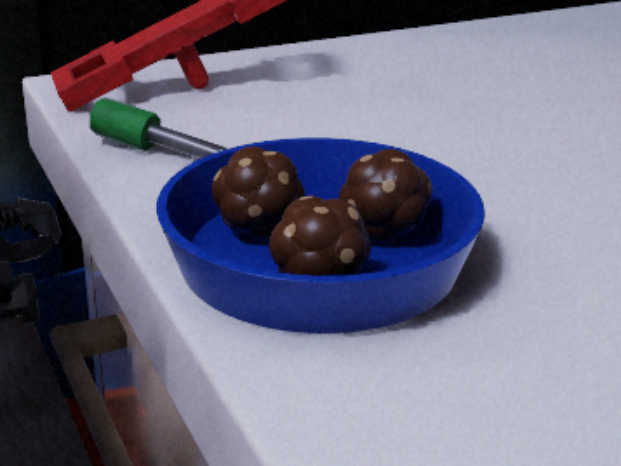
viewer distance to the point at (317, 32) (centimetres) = 71.8
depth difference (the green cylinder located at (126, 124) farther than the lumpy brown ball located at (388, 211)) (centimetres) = 8.4
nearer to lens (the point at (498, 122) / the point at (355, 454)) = point at (355, 454)
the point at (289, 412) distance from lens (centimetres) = 27.8
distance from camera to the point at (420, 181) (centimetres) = 34.5
